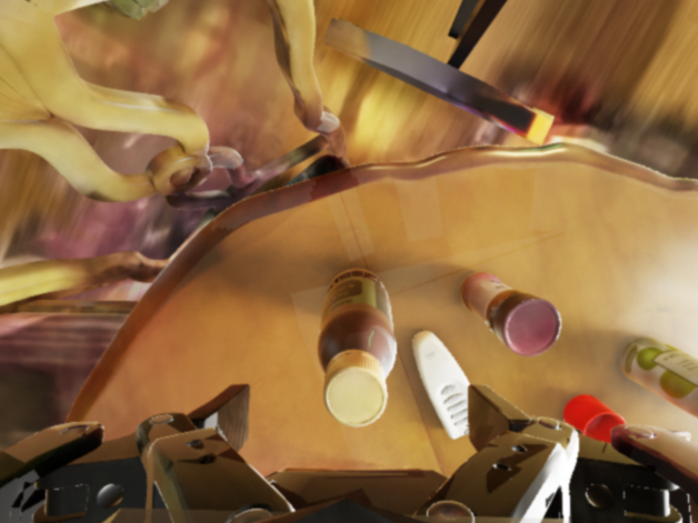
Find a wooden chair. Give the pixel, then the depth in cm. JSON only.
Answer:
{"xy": [7, 90], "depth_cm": 23.5}

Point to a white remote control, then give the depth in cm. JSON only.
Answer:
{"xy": [448, 374], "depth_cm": 35.9}

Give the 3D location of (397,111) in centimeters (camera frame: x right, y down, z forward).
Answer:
(16.4, -49.8, 106.1)

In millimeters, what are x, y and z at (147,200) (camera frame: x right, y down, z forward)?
(-683, -210, 1129)

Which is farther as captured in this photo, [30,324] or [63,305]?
[63,305]

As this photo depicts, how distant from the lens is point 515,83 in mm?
1036

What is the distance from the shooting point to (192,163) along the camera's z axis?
41.9 centimetres

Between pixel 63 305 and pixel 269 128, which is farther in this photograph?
pixel 269 128

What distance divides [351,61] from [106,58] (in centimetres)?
79.1

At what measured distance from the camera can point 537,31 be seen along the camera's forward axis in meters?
1.011

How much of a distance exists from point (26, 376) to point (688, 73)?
6.549 ft

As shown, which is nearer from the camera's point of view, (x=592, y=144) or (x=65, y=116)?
(x=65, y=116)

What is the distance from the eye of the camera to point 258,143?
109.0 cm

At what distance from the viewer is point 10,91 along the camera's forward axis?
0.778ft

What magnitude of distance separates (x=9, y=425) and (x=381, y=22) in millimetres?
1412

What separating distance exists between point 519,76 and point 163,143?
1.196 meters

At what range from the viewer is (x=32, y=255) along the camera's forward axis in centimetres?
116.9

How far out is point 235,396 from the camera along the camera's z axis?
115mm

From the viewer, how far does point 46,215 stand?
114.7cm
